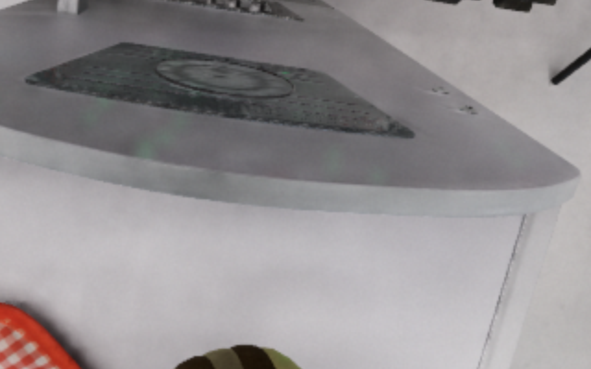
distance from the red checked cloth located at (0, 360) to the curved panel located at (69, 74) is roughly 4.6 inches
From the viewpoint of this photo, the red checked cloth located at (0, 360) is 8.6 inches away.
From the lens, point (307, 362) is about 9.6 inches away.
The range from the camera to the curved panel located at (69, 74) is 7.8 inches.
Between point (72, 262) and point (198, 139), the one that lies farther from the camera is point (72, 262).
Point (447, 358) sits 9.9 inches from the camera.
In the depth comparison of point (292, 366) and point (242, 285), the closer one is point (292, 366).
